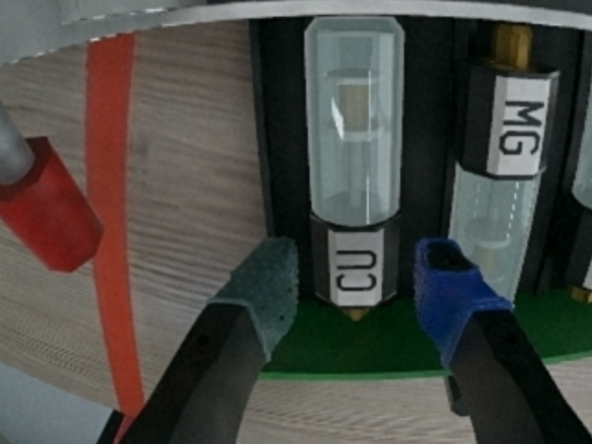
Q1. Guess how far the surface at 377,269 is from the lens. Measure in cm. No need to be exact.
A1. Maybe 13 centimeters.

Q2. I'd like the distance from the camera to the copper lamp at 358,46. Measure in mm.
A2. I'd say 97 millimeters.

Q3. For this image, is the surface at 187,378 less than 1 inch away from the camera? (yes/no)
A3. No.

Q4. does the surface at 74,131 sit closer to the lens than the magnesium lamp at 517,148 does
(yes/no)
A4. No.

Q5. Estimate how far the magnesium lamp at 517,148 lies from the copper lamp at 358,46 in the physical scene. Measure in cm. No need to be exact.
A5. Looks like 5 centimeters.

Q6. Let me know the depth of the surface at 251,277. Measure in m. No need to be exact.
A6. Roughly 0.10 meters from the viewpoint.

